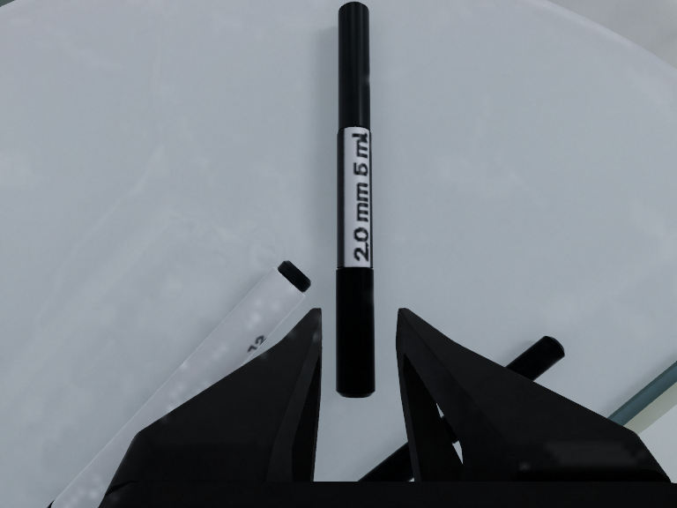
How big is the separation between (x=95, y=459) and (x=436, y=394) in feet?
0.368

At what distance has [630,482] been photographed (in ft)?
0.158

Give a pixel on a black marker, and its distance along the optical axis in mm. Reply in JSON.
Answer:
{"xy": [356, 138], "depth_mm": 144}

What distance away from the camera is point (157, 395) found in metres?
0.132

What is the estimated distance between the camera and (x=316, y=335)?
105 mm

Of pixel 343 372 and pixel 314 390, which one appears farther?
pixel 343 372

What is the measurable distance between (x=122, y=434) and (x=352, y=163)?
114 mm

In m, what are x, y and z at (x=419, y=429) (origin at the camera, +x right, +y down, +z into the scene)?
(0.020, 0.044, 0.106)

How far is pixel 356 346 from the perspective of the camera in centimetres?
13.4

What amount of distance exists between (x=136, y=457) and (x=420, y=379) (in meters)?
0.079

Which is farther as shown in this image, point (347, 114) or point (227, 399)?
point (347, 114)

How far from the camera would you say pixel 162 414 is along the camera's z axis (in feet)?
0.423

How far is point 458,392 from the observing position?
0.231 feet

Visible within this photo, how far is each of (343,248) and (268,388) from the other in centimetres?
7.6

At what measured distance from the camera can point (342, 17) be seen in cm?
15.2

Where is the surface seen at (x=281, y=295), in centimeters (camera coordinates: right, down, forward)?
(-1.8, 1.3, 13.4)

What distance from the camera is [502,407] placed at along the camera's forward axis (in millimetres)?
62

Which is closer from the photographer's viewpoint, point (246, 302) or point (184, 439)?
point (184, 439)
